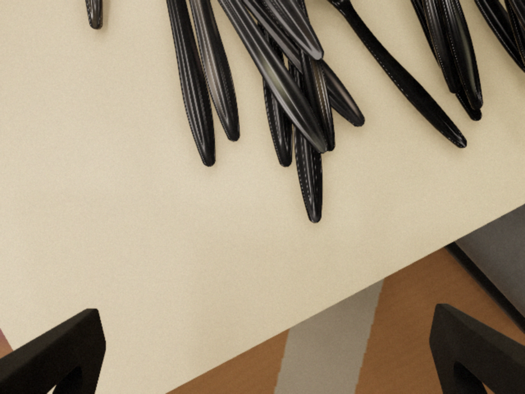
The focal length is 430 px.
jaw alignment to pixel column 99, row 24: left 3 inches; up 3 inches
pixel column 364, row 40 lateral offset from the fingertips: right 2 inches
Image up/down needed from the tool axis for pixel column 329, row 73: up
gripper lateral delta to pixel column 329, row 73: right 1 inch
